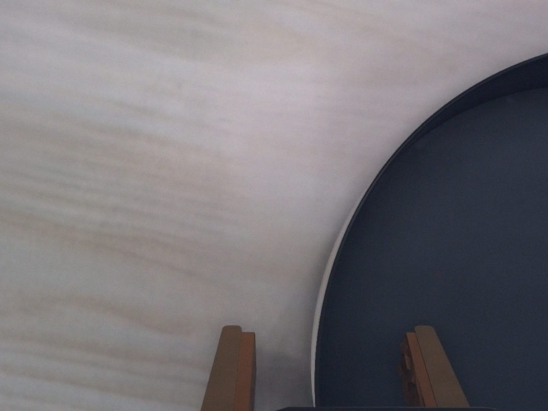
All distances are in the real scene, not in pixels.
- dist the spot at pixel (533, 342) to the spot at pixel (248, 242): 8.2 centimetres
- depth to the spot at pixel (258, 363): 14.7 centimetres
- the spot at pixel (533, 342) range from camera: 14.4 centimetres
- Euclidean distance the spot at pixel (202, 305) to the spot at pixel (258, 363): 2.2 centimetres
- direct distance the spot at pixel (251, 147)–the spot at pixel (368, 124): 3.4 centimetres
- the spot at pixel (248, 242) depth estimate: 15.0 centimetres
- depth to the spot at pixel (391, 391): 14.4 centimetres
